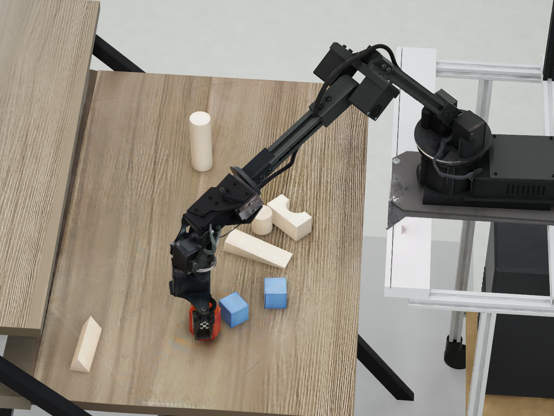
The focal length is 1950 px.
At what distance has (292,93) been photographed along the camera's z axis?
113.41 inches

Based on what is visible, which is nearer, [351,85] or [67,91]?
[351,85]

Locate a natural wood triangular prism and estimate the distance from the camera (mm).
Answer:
(88,330), 2515 mm

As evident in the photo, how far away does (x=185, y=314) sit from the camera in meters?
2.565

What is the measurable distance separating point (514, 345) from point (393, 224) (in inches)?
19.58

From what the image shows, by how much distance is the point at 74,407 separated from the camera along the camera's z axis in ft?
8.062

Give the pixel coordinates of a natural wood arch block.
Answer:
(296, 225)

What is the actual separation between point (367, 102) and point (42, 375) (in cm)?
54.2

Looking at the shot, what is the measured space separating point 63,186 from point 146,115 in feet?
1.078

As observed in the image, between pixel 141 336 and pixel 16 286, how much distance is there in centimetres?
20.2

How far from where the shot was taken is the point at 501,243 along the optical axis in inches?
118.67

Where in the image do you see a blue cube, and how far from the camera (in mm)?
(231, 306), 2538 mm

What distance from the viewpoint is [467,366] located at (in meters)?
3.231

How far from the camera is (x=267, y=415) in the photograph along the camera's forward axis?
2.453 meters

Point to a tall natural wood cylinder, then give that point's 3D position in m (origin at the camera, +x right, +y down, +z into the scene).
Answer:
[202, 121], at (-0.103, -0.120, 2.701)

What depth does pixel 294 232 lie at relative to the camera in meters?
2.655

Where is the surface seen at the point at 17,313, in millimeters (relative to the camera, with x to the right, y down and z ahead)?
(-317, 128, 2385)

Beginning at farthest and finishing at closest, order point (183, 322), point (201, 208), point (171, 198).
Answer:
1. point (171, 198)
2. point (183, 322)
3. point (201, 208)

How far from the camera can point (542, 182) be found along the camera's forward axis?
2670 millimetres

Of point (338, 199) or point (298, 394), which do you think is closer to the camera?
point (298, 394)

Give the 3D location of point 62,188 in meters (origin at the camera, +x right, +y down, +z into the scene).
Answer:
(-0.280, -0.026, 2.541)
